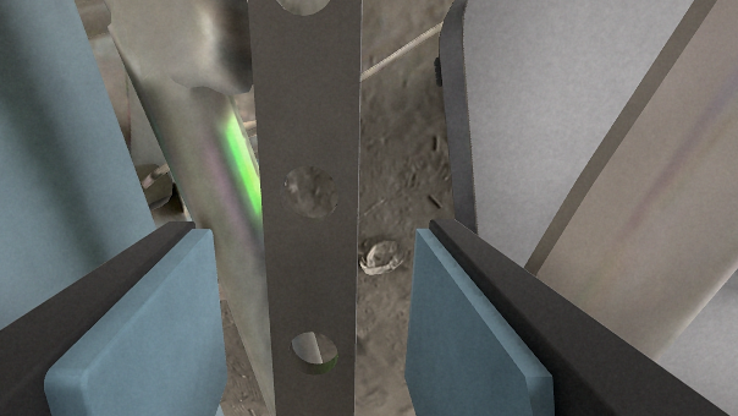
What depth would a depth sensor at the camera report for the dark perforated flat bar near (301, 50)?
~7.5 centimeters

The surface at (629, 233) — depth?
~6.8 centimeters

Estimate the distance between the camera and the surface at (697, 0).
~6.3 centimeters

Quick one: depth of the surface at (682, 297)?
~7.0 centimeters

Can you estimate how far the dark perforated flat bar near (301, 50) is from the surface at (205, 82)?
~2.1 centimeters

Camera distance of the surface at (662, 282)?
~7.0 centimeters

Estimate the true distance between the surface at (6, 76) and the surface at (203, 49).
~6.2 centimeters

